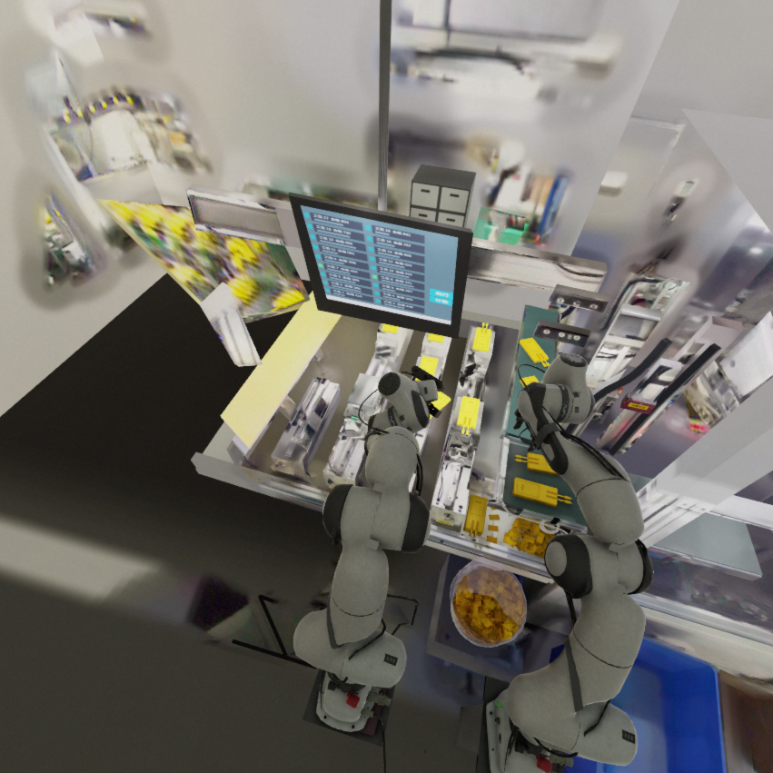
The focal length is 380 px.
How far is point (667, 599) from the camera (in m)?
1.206
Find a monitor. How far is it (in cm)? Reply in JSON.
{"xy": [401, 220], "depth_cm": 120.2}
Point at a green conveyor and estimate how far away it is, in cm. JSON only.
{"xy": [541, 478], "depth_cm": 131.0}
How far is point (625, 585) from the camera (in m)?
0.747
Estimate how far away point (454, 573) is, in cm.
159.7
